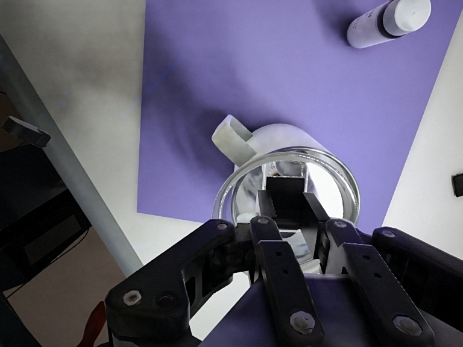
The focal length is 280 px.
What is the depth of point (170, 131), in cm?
26.9
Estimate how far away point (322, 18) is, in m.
0.23
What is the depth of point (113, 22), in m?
0.24
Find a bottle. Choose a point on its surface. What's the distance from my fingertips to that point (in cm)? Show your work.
Where the fingertips would meet: pixel (283, 206), depth: about 16.8 cm
Bottle: pixel (377, 34), depth: about 18.7 cm
Ahead = object depth - fingertip depth = 18.7 - 16.8 = 1.9 cm
Right of the fingertips: about 6.7 cm
Down from the fingertips: about -11.5 cm
Straight-line distance = sqrt(ahead^2 + right^2 + down^2) = sqrt(1.9^2 + 6.7^2 + (-11.5)^2) = 13.4 cm
